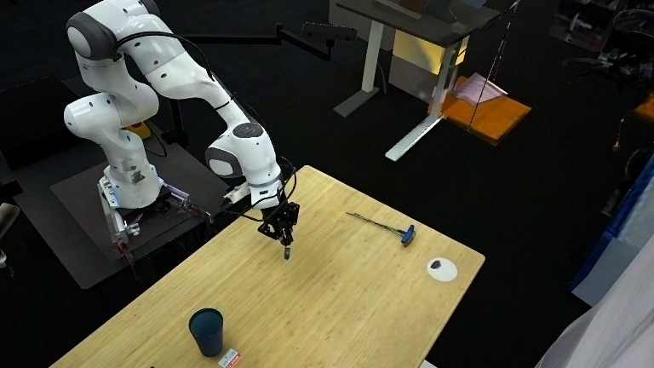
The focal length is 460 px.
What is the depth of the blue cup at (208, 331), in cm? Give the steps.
Actual size ≈ 7.4 cm
Endpoints: (195, 339), (222, 325)
Apparent size = sqrt((222 - 195)^2 + (339 - 325)^2) = 30 px
Distance = focal length * actual size / apparent size = 460 * 7.4 / 30 = 113.5 cm
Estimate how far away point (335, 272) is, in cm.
146.2
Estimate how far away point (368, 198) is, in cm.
172.5
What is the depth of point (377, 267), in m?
1.48
